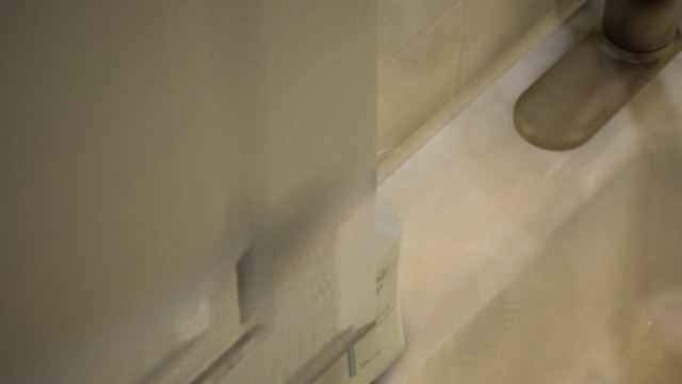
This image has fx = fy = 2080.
Prompt: Check which of the surface at <222, 10> and the surface at <525, 95> is farther from the camera.
Response: the surface at <525, 95>

Prompt: How much distance separates the camera from the surface at <9, 64>?
Response: ~54.3 cm

Prompt: The surface at <238, 381> — depth?
Response: ~75.2 cm

Prompt: Given 70 cm, is the surface at <538, 117> nearer the camera than that?
Response: no

Prompt: Please give distance of the surface at <238, 381> from the surface at <525, 95>.
Response: ~81.1 cm

Prompt: how far away is the surface at <317, 171> from the camera in this shot
Response: ~71.4 cm

